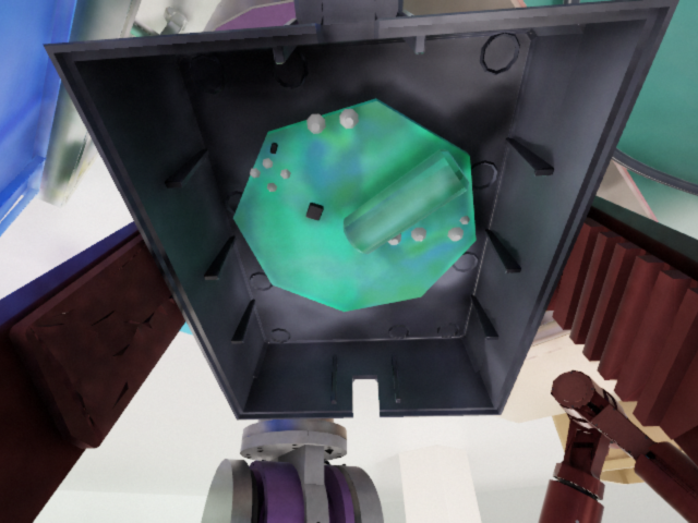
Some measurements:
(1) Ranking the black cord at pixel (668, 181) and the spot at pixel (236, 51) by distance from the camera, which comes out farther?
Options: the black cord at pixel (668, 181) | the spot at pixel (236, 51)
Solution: the black cord at pixel (668, 181)
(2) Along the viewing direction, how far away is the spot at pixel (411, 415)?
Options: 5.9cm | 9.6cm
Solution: 9.6cm
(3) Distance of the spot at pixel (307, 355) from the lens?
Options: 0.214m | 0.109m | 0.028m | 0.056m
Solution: 0.109m
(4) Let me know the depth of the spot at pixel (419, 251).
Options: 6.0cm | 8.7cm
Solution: 8.7cm
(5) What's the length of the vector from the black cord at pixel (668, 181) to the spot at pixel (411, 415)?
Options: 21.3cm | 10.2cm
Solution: 21.3cm
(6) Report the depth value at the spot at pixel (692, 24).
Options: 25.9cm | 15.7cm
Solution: 15.7cm
